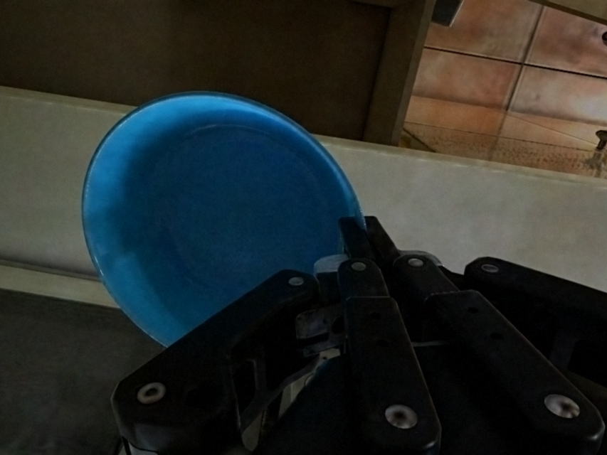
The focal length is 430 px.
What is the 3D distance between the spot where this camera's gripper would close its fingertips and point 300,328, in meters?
0.062

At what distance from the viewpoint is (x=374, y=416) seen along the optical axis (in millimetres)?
68

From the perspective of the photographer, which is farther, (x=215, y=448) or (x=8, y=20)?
(x=8, y=20)

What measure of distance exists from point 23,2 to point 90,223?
0.531 metres

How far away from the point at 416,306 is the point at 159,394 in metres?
0.063

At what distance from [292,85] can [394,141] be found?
189mm

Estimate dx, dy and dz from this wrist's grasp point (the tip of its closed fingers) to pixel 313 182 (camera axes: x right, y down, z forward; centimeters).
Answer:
(-1.6, -2.4, 1.7)

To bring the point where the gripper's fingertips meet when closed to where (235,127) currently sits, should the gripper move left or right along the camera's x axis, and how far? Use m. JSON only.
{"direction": "left", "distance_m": 0.049}

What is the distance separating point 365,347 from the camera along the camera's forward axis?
0.084 meters

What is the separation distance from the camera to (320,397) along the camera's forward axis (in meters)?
0.081

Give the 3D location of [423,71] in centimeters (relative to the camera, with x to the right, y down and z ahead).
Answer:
(34.5, -45.0, 126.8)

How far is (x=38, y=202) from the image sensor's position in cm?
41.2

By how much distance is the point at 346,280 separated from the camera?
0.379 feet

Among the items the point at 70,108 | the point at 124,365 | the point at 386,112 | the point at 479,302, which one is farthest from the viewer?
the point at 386,112

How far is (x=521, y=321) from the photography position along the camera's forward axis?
12.1 centimetres

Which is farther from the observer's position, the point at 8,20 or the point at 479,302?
the point at 8,20

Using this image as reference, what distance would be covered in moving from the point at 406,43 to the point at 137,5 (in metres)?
0.341

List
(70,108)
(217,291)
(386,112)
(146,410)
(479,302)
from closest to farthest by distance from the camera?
(146,410)
(479,302)
(217,291)
(70,108)
(386,112)

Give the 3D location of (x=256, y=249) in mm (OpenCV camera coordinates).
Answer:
(-22, 11, 205)

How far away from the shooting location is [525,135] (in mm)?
737

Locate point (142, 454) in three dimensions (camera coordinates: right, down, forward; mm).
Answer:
(-29, 42, 78)

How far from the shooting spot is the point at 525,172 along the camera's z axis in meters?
0.424

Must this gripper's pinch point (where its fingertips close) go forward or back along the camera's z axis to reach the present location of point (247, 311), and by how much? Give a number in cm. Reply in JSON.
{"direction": "back", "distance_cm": 6.6}

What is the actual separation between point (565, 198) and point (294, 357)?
41.0 cm

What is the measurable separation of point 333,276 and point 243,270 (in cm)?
9.1

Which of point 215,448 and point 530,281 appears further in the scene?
point 530,281

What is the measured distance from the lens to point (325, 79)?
0.590 m
